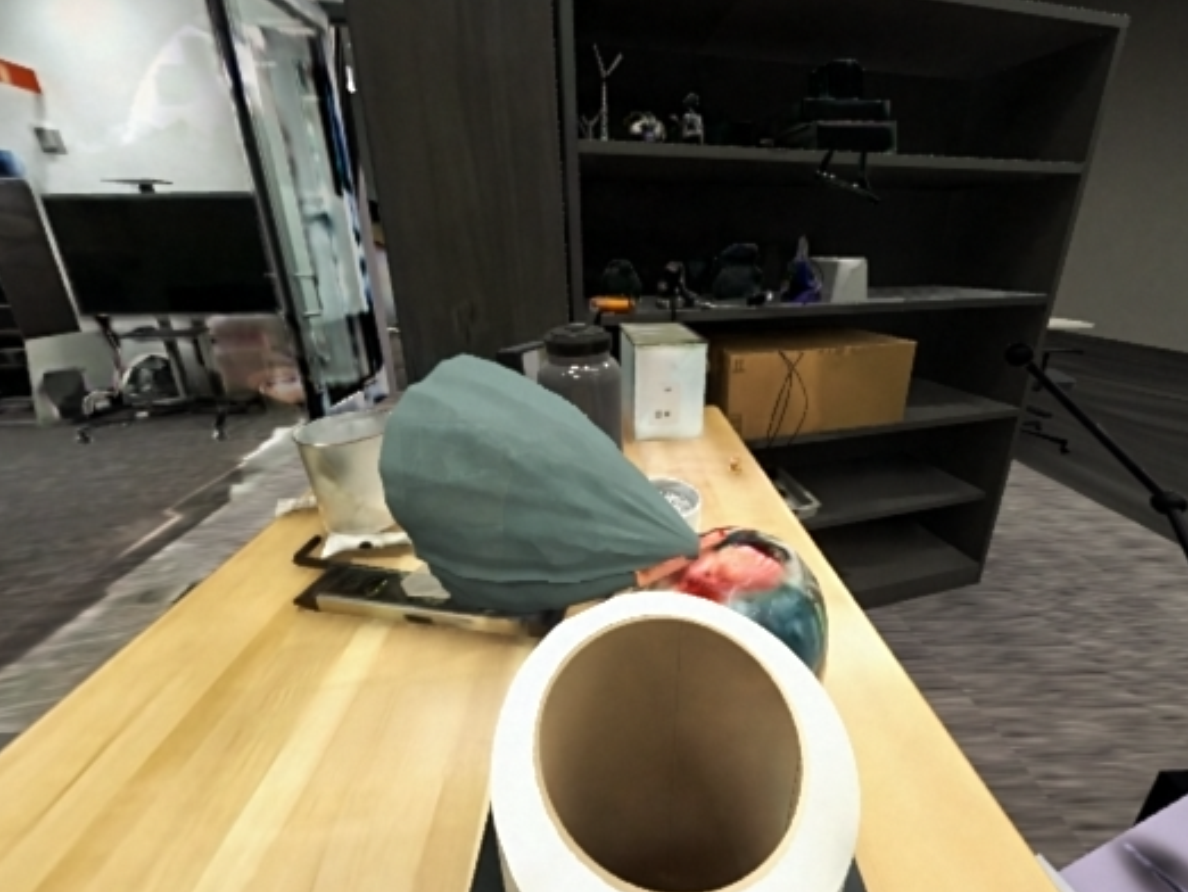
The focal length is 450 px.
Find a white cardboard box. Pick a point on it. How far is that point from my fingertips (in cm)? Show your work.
Where the fingertips would meet: at (657, 771), depth ≈ 9.7 cm
White cardboard box: at (647, 385), depth ≈ 68.7 cm
Forward = object depth - fingertip depth = 68.7 - 9.7 = 59.0 cm
Right of the fingertips ≈ 2.6 cm
Down from the fingertips ≈ -9.0 cm
Distance = sqrt(forward^2 + right^2 + down^2) = sqrt(59.0^2 + 2.6^2 + (-9.0)^2) = 59.7 cm
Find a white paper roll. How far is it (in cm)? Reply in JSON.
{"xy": [658, 758], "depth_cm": 10.3}
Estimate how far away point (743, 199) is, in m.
1.534
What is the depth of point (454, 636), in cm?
36.2
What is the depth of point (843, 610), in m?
0.386
